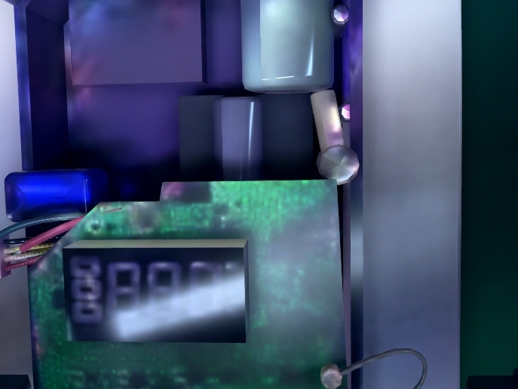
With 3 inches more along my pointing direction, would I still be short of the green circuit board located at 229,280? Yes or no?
No.
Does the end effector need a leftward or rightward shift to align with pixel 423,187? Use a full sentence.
Measured against the claw, pixel 423,187 lies right.
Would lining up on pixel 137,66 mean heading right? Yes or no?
No.
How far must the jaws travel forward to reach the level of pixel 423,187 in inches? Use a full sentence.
Along the tool axis, pixel 423,187 sits beyond the tool tip by 3.2 inches.
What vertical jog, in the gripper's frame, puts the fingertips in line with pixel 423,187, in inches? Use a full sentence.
The gripper's vertical error to pixel 423,187, expressed in its own frame, is 0.4 inches down.
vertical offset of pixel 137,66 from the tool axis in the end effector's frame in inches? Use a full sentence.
In the gripper's frame, pixel 137,66 sits relative to its pointing line, up or down, at 1.0 inches up.
